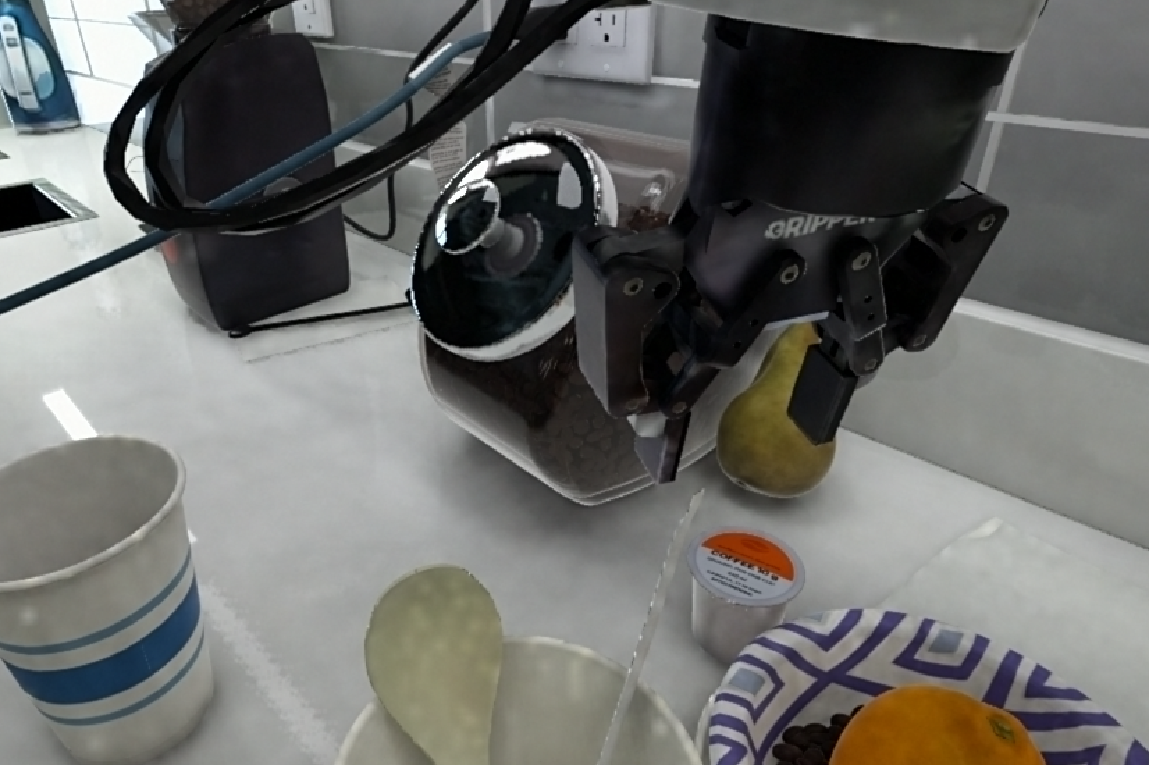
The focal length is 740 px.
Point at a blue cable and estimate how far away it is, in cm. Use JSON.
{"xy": [132, 249], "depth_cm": 45.7}
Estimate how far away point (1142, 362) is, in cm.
36.2
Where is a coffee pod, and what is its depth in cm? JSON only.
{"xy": [740, 582], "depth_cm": 31.6}
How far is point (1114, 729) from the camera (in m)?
0.26
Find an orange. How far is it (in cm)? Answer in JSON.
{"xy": [925, 764], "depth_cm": 22.7}
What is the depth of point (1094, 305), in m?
0.39
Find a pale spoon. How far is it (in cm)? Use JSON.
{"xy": [408, 662], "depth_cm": 19.7}
